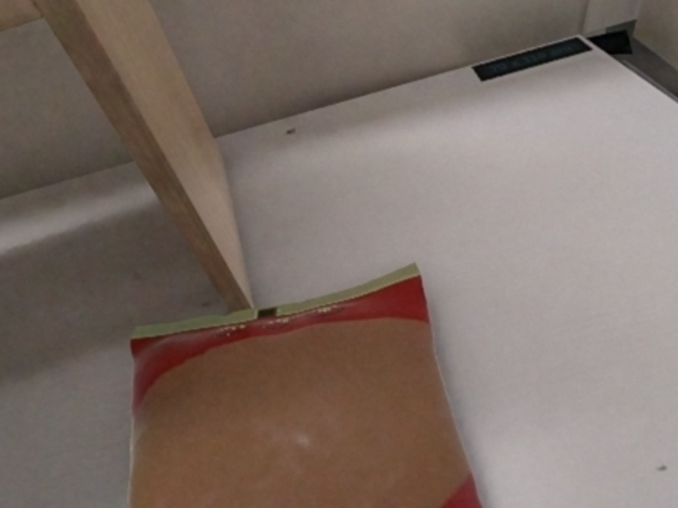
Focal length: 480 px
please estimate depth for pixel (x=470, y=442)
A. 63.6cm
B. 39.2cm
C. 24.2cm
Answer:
C
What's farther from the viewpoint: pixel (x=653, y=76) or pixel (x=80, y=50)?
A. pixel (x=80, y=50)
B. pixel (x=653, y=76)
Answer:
B
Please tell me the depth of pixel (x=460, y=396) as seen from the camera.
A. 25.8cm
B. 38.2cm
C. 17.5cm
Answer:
A
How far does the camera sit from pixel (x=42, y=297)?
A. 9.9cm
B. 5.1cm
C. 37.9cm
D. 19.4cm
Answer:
C
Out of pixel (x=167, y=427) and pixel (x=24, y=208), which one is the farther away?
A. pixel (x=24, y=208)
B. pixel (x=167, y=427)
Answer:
A
